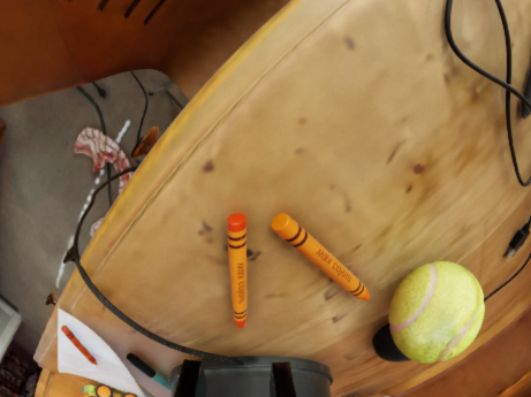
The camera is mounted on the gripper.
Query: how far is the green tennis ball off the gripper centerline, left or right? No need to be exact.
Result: It's 10 cm right.
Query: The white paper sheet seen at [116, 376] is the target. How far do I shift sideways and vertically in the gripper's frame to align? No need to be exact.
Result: It's 16 cm left and 19 cm down in the gripper's frame.
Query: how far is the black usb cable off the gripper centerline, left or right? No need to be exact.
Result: It's 22 cm right.
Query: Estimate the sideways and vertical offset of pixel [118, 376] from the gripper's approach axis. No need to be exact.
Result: To center pixel [118, 376] on the tool axis, the gripper moves 16 cm left and 19 cm down.
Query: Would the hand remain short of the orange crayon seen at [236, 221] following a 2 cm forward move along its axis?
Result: Yep
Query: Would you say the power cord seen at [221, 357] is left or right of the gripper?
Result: left
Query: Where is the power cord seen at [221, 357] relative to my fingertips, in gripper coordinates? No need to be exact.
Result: The TCP reaches the power cord seen at [221, 357] after a tool-frame translation of 1 cm left, 6 cm down and 6 cm forward.
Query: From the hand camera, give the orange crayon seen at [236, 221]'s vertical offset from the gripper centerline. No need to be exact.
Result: Approximately 6 cm up.
